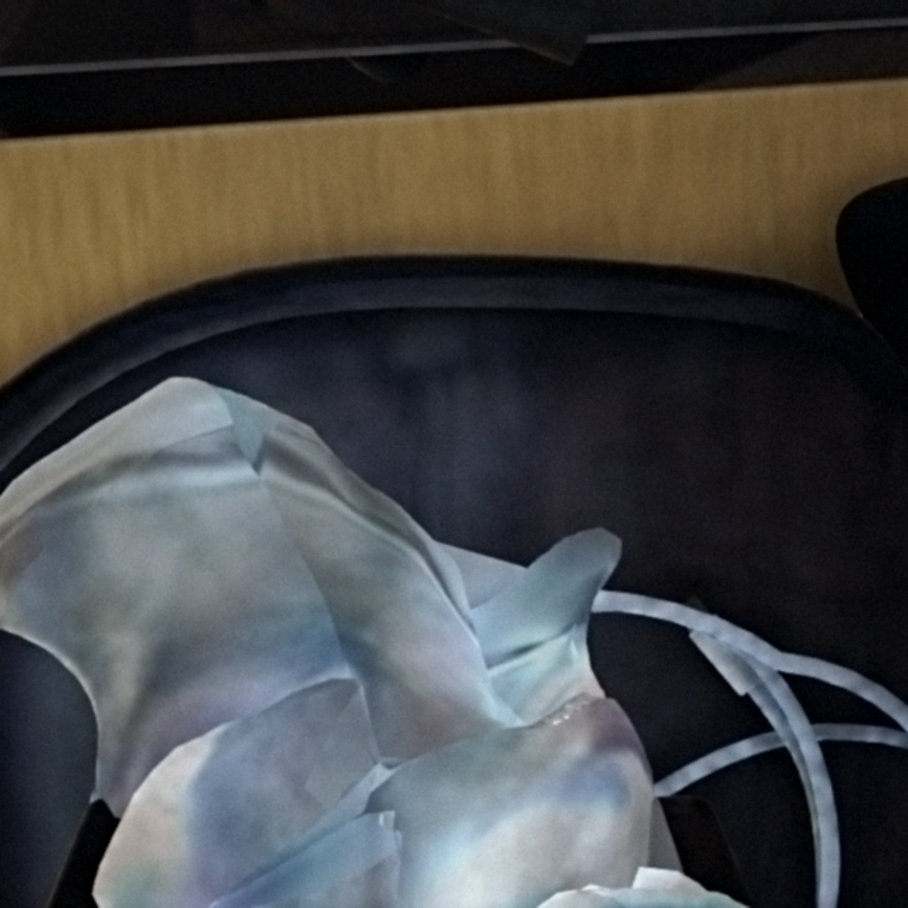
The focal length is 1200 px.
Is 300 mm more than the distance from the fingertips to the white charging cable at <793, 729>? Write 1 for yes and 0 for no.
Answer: 1
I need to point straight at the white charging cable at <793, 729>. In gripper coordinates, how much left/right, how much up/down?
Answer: right: 87 mm and down: 50 mm
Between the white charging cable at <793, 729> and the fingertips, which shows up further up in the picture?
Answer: the white charging cable at <793, 729>
